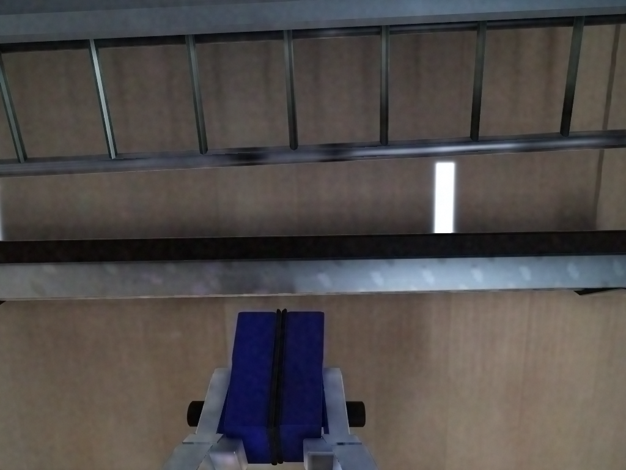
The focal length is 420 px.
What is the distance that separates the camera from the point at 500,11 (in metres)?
0.07

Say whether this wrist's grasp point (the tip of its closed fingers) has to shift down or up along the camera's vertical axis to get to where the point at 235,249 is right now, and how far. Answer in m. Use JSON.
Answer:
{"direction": "up", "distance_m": 0.023}

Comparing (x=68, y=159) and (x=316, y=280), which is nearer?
(x=68, y=159)

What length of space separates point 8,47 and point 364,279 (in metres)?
0.12

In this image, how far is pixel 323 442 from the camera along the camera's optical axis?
94 mm

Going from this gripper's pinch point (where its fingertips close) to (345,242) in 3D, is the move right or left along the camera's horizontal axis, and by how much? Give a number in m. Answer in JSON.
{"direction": "right", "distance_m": 0.020}

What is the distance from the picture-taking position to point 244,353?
0.11 meters

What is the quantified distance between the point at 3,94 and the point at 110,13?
0.03 meters

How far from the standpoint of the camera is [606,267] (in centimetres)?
14.9

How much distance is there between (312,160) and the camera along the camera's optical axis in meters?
0.09

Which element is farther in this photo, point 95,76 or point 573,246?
point 573,246

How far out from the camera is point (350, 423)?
0.339 ft

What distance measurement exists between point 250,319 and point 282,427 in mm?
31

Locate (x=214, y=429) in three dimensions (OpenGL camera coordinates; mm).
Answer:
(-22, -44, -95)

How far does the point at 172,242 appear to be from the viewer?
145mm

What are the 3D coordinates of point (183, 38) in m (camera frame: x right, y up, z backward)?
(-0.025, 0.038, -0.082)

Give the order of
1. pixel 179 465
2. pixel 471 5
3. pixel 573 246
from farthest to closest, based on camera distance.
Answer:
pixel 573 246 → pixel 179 465 → pixel 471 5

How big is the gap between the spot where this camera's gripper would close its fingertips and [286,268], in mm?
27

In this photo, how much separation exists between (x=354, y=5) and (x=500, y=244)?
0.10m

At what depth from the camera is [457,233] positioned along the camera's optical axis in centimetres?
14.5

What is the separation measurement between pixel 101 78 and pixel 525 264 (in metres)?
0.14

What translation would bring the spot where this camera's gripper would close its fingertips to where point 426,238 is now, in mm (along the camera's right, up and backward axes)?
(48, 27, -18)

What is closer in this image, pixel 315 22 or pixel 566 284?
pixel 315 22

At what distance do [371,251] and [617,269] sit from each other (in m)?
0.09

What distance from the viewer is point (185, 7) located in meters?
0.07

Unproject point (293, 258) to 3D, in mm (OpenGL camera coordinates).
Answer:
(-7, -8, -148)

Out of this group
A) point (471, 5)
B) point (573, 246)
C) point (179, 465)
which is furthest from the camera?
point (573, 246)
